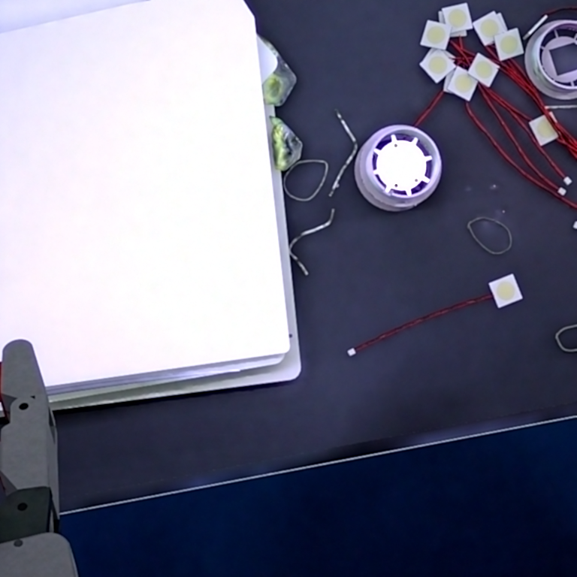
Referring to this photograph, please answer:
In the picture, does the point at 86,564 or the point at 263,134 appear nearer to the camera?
the point at 263,134

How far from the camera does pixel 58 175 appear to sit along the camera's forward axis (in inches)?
51.36

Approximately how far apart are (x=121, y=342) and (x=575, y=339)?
1.081 ft

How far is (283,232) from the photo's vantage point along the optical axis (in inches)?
53.28

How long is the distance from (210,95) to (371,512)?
2.914 ft

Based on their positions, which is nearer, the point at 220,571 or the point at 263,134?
the point at 263,134

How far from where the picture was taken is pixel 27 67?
130.8 centimetres

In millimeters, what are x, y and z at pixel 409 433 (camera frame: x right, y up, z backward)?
(85, -103, -1367)

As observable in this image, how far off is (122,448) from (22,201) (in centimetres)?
18.7

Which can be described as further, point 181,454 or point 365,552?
point 365,552

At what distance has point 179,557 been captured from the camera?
2.088 meters

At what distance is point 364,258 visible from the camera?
137.3cm

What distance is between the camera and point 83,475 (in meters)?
1.341

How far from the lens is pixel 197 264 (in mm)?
1311

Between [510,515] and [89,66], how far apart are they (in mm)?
985

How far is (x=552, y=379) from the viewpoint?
1.380 metres

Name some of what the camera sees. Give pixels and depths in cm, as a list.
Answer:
- white square lamp chip (503, 291): 137.9 cm
- ring (548, 89): 139.3 cm

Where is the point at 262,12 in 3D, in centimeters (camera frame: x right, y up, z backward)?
(-1.9, 19.7, -137.8)
